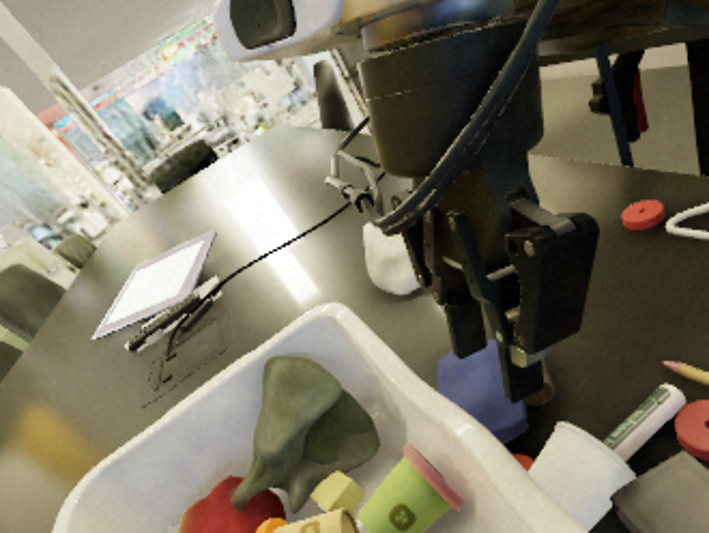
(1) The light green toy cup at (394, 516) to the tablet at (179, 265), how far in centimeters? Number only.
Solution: 96.3
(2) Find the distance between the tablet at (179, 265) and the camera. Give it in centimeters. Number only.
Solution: 111.9
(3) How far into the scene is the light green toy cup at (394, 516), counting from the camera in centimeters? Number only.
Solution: 26.2
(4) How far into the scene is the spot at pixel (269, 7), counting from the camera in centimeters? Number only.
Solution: 19.2
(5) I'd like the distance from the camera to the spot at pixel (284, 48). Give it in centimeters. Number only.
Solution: 19.7
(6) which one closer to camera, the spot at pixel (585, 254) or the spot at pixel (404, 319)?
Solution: spot at pixel (585, 254)
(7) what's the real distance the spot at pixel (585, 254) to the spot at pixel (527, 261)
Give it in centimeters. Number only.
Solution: 2.2
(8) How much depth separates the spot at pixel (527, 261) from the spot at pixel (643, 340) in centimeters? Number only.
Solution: 14.6
